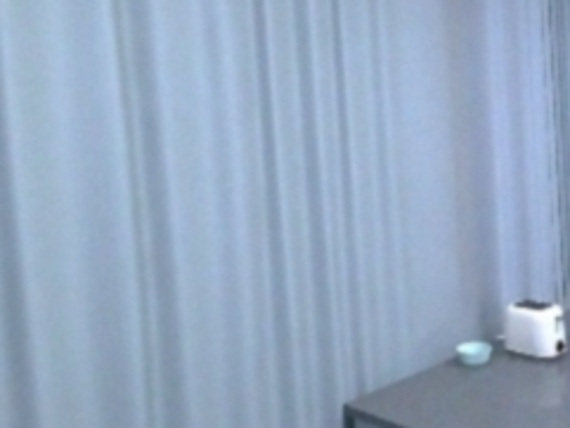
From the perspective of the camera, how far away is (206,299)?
173.2cm

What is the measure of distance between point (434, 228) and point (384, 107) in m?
0.470

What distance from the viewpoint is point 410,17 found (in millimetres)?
2062

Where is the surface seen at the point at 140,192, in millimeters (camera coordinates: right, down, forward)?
(-320, -56, 1657)

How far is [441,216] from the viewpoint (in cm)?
214.5

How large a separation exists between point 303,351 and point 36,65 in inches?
38.84

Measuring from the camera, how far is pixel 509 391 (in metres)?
1.779

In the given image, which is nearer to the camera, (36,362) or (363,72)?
(36,362)

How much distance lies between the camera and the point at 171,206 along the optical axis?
5.415 ft

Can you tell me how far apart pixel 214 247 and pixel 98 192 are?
0.311 m

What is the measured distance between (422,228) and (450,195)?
17.0 cm

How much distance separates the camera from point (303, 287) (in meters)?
1.895

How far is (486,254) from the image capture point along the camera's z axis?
2296 mm

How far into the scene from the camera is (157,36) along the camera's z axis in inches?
63.66

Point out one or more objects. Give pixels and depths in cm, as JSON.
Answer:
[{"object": "cream white toaster", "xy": [528, 322], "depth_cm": 199.6}]

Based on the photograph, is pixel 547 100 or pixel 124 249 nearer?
pixel 124 249

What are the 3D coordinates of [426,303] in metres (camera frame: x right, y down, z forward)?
(0.499, 0.318, 2.140)

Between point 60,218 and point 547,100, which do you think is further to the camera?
point 547,100
